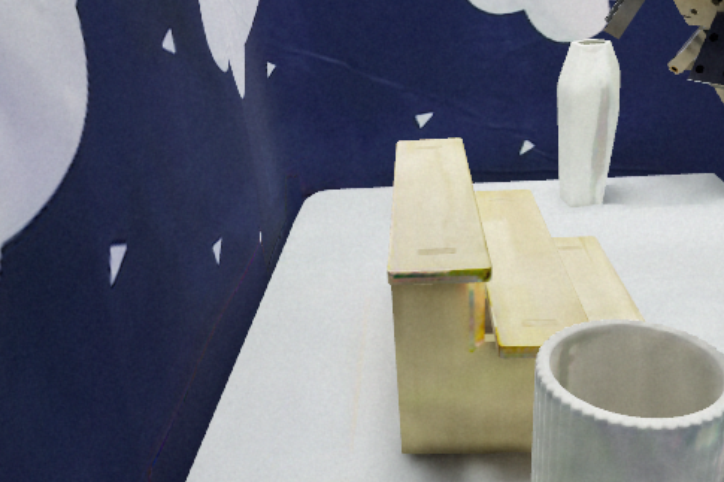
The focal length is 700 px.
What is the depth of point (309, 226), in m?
0.982
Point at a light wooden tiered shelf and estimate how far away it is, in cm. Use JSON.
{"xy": [432, 236], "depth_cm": 49.2}
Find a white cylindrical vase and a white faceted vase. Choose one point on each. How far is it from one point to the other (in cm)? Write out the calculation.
White cylindrical vase: at (639, 429), depth ~ 24.6 cm
White faceted vase: at (578, 99), depth ~ 89.8 cm
Difference in the image plane ~ 31.8 cm
Depth difference = 89.8 - 24.6 = 65.2 cm
Distance = sqrt(difference in the image plane**2 + depth difference**2) = sqrt(31.8**2 + 65.2**2) = 72.5 cm
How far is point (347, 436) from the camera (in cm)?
56.4
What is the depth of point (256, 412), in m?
0.601
